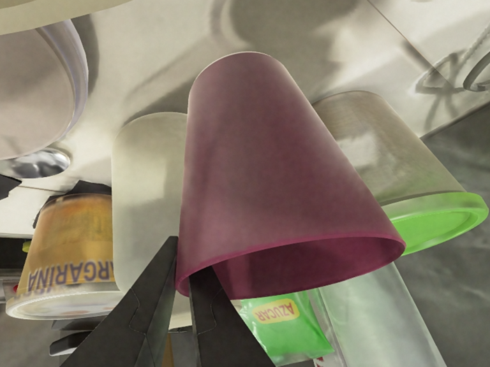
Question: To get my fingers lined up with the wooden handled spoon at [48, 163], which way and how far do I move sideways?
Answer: left: 131 millimeters

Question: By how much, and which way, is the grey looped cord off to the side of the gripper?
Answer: right: 208 millimeters

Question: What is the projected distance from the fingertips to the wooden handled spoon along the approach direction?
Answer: 132 millimeters

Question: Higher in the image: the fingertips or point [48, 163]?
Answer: point [48, 163]

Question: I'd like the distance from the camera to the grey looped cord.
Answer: 212 millimeters

